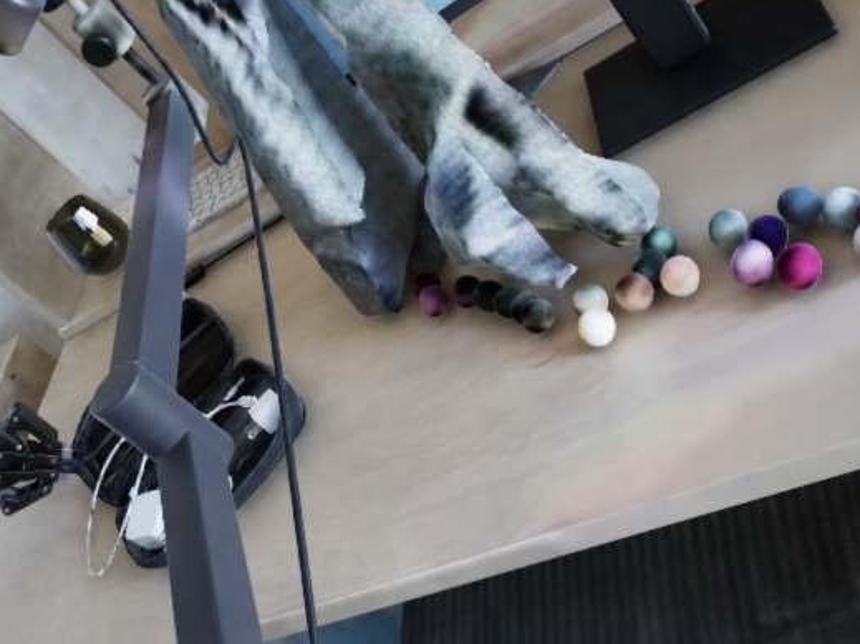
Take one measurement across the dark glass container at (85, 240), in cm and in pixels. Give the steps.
Real size ≈ 8.9 cm
Opposite edges: (67, 259), (114, 213)
Size in the image = √((114 − 67)² + (259 − 213)²) = 66 px
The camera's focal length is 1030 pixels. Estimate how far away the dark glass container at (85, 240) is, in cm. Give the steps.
Distance from the camera = focal length × real size ÷ size in the image = 1030 × 8.9 ÷ 66 = 138.9 cm
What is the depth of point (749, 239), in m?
0.684
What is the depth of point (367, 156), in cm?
90.6
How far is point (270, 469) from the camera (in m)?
0.926
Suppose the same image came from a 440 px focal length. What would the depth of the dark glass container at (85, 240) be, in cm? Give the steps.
Distance from the camera = focal length × real size ÷ size in the image = 440 × 8.9 ÷ 66 = 59.3 cm
